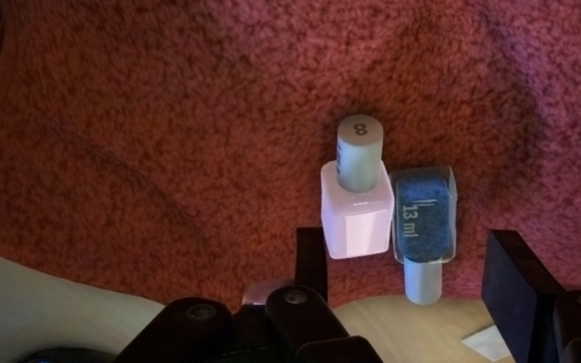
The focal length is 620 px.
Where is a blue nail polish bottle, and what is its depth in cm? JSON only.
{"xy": [417, 243], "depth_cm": 27.0}
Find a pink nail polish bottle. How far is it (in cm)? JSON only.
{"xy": [358, 234], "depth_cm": 26.1}
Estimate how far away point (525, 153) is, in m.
0.246
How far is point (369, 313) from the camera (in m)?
0.372
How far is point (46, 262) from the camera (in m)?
0.255
